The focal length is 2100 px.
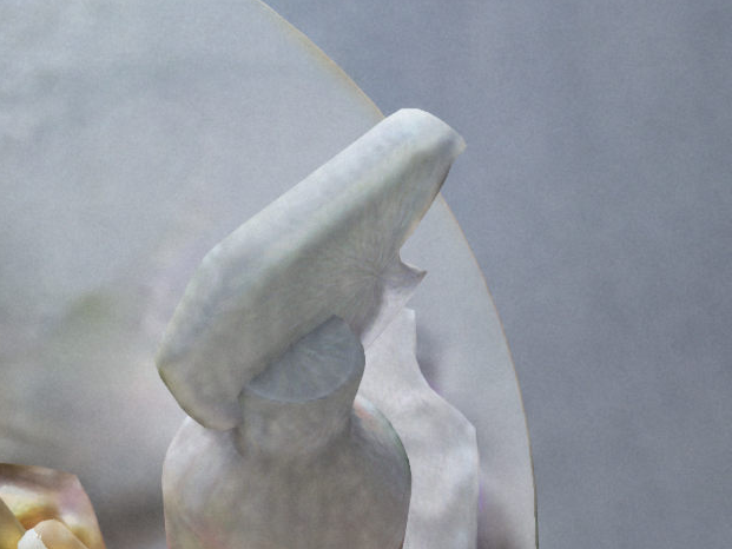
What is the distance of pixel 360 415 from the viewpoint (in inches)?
17.46

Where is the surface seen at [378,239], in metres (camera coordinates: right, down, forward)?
(0.003, -0.007, 0.431)

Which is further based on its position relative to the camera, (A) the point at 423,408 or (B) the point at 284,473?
(A) the point at 423,408

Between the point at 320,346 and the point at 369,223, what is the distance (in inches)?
1.10

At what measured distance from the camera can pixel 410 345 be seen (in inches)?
25.60

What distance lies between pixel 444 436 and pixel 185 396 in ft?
0.72

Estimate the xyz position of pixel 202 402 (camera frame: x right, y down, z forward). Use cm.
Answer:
(-3.2, 2.5, 40.9)

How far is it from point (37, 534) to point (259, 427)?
20.8 cm

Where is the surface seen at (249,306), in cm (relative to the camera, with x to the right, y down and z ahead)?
(-2.3, 0.6, 41.1)

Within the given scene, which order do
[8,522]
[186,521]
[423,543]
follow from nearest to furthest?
[8,522] → [186,521] → [423,543]

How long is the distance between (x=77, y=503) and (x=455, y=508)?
10.9cm

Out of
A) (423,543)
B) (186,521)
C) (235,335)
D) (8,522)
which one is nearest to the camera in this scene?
(8,522)

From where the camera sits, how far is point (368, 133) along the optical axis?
0.44 metres

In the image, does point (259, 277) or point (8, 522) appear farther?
point (259, 277)

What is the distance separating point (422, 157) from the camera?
0.43 meters

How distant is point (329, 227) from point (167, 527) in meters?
0.08

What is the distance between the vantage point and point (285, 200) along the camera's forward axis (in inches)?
16.62

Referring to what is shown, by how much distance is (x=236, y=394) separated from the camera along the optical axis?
1.355 ft

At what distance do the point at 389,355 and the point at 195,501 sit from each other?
8.36 inches

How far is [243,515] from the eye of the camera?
16.99 inches

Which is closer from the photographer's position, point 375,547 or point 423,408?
point 375,547

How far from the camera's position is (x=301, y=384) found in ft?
1.36

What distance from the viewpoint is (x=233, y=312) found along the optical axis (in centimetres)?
40.9
